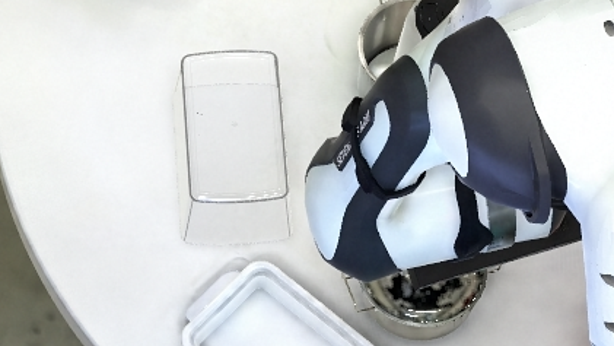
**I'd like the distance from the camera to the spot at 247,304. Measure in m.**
2.74 metres.

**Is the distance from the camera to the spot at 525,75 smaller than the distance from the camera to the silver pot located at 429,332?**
Yep.

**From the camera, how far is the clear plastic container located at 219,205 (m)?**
2.72 metres.

